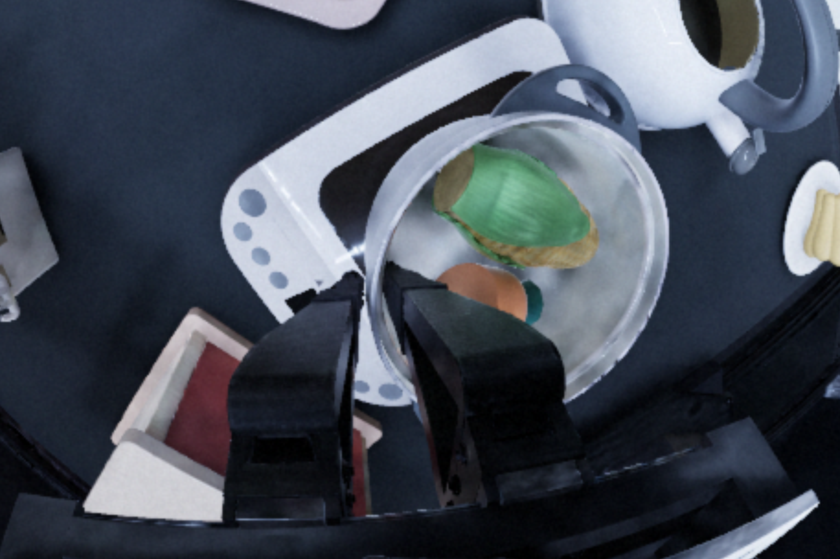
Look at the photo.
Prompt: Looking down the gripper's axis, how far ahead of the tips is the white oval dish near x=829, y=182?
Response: 7.5 centimeters along the approach axis.

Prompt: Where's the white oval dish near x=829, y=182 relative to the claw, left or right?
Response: That's right.

